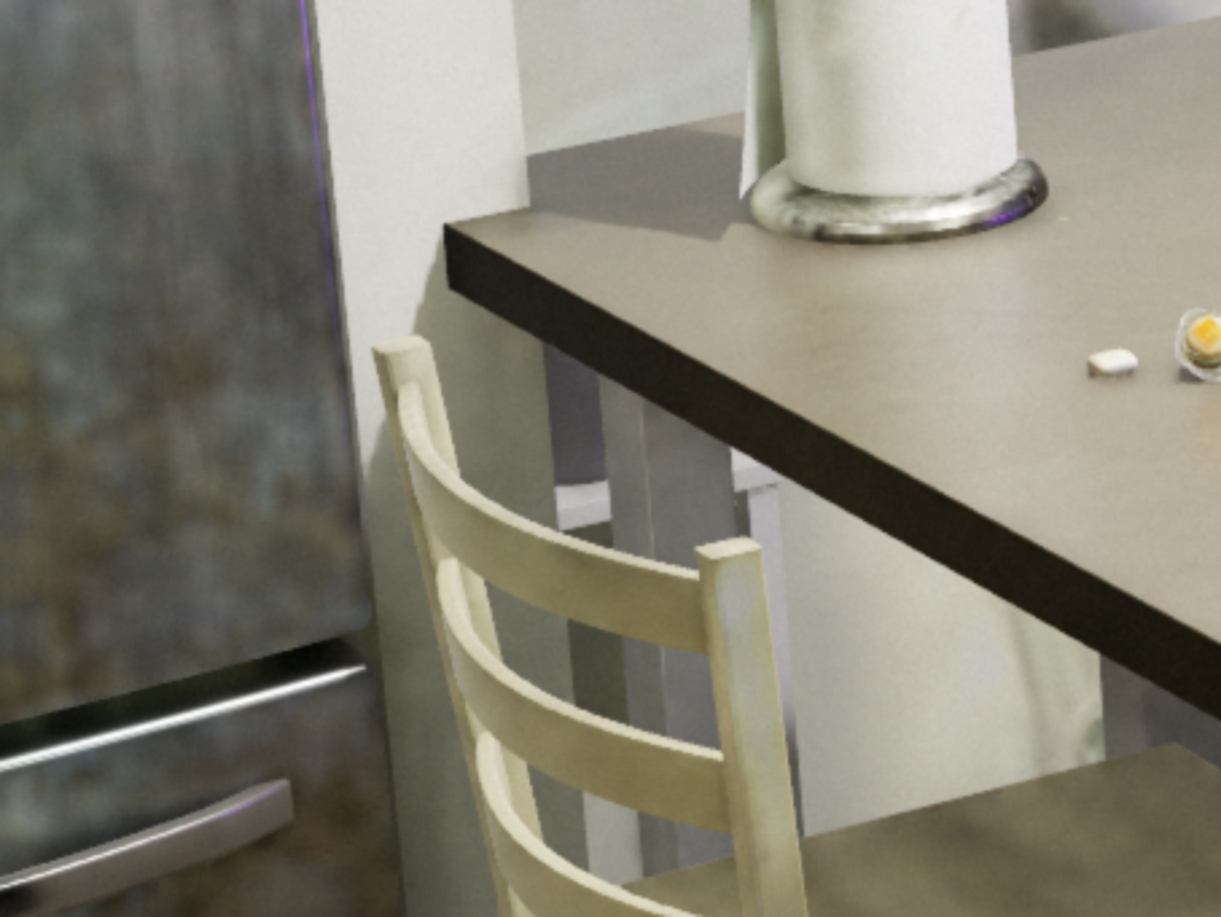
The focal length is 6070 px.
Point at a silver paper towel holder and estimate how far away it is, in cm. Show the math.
Location: (832, 213)
Edge pixels: (750, 205), (1048, 194)
Apparent size = √((1048 - 750)² + (205 - 194)²) = 298 px
Physical size ≈ 17.6 cm
Distance from the camera = focal length × physical size / apparent size = 6070 × 17.6 / 298 = 358.5 cm
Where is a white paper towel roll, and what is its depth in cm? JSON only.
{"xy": [826, 68], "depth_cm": 354.0}
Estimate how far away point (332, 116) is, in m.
3.568
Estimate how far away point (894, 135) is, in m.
3.544
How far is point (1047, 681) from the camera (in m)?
4.761
